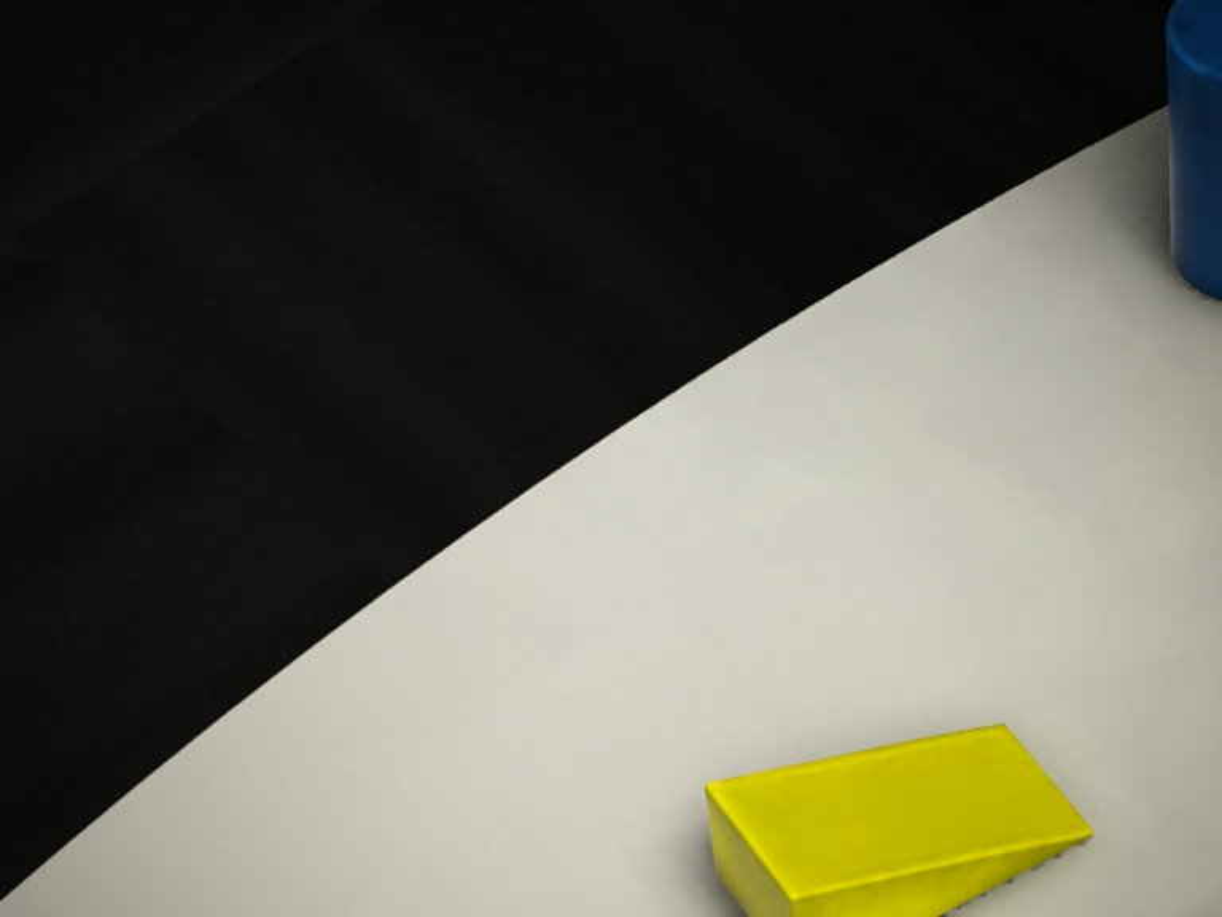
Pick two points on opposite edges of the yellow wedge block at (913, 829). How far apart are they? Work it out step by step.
True size ≈ 6.3 cm
Opposite edges: (716, 871), (1067, 798)
Apparent size = √((1067 - 716)² + (871 - 798)²) = 359 px
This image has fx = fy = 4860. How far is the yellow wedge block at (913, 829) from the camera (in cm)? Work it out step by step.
Distance = focal length × true size / apparent size = 4860 × 6.3 / 359 = 85.3 cm
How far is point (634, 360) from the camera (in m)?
1.88
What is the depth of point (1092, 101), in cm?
194.8
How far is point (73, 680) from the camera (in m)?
1.81
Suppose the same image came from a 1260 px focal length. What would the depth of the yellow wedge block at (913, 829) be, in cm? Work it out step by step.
Distance = focal length × true size / apparent size = 1260 × 6.3 / 359 = 22.1 cm
